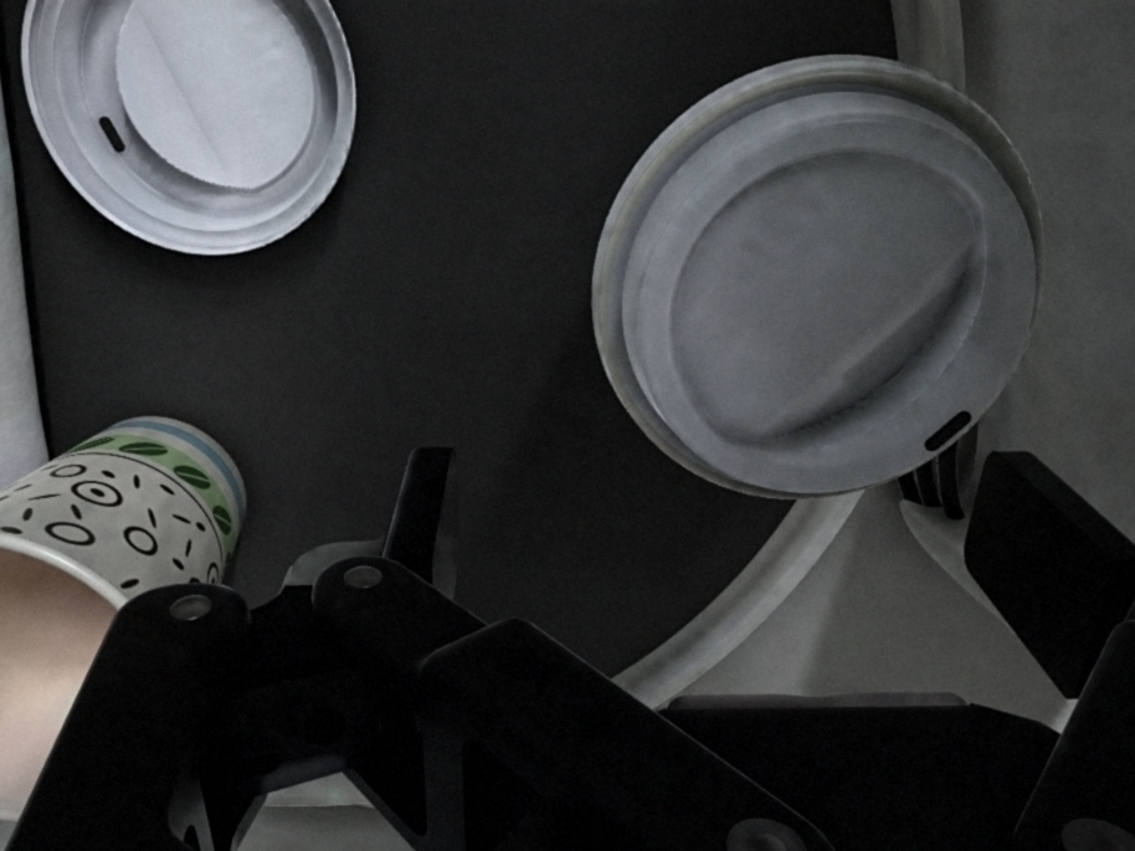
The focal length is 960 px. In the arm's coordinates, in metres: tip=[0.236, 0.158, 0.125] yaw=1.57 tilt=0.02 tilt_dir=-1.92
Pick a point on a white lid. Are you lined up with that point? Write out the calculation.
White lid: at (799, 218)
Spot straight below the gripper: (684, 414)
Gap right in the image ≈ 0.019 m
Gap up in the image ≈ 0.038 m
Image right, in the arm's axes = (cos(yaw), sin(yaw)) = (cos(1.57), sin(1.57)) = (0.001, 1.000)
Image up, in the arm's axes = (-sin(yaw), cos(yaw)) = (-1.000, 0.001)
Move = gap right × image right + gap up × image up = 0.019 × (0.001, 1.000) + 0.038 × (-1.000, 0.001) = (-0.038, 0.019) m
New position = tip + move = (0.236, 0.158) + (-0.038, 0.019) = (0.198, 0.177) m
Length of the move = √((-0.038)² + 0.019²) = 0.042 m
Lined up (within 0.02 m)? 0.042 ≥ 0.02, so no
